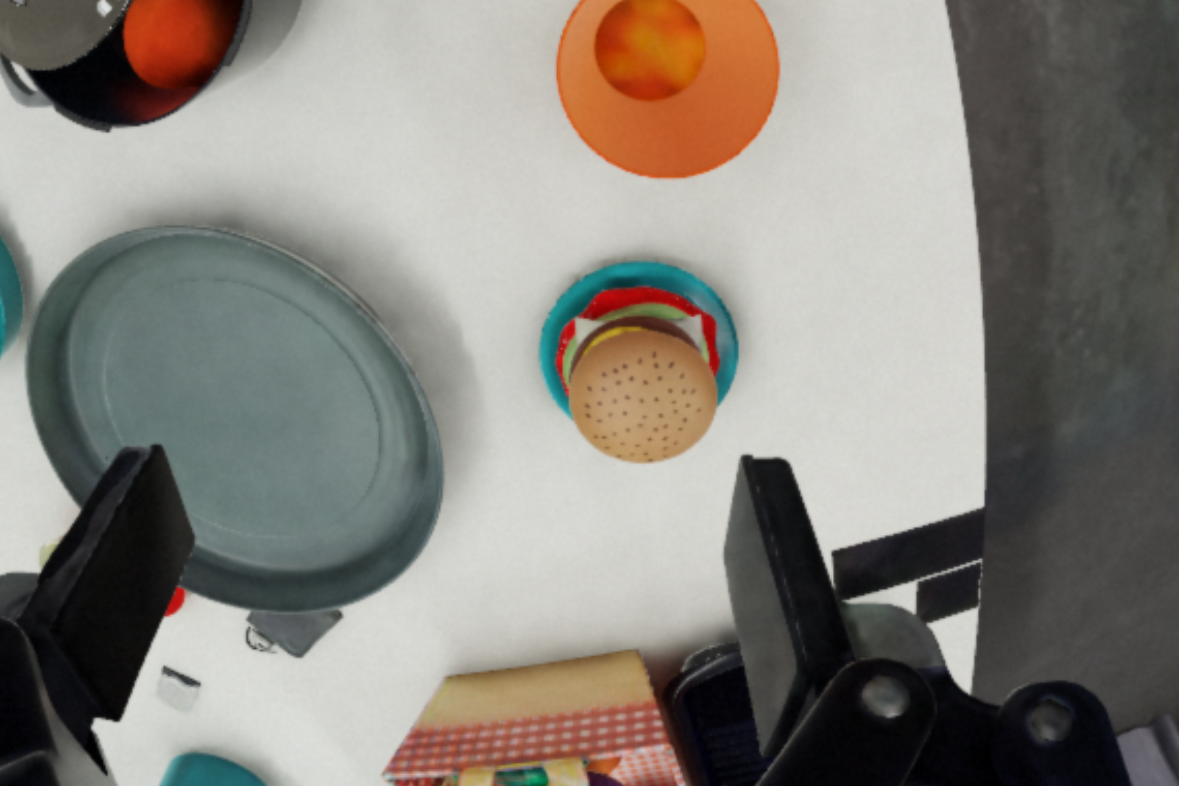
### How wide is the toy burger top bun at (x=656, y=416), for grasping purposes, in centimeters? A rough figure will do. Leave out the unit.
7

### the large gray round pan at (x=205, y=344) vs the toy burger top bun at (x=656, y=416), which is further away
large gray round pan

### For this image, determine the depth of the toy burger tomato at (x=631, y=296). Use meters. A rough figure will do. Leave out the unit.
0.36

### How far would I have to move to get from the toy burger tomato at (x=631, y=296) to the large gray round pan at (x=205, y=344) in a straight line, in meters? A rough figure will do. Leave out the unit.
0.23

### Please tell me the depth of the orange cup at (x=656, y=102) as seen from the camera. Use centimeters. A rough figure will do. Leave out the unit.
34

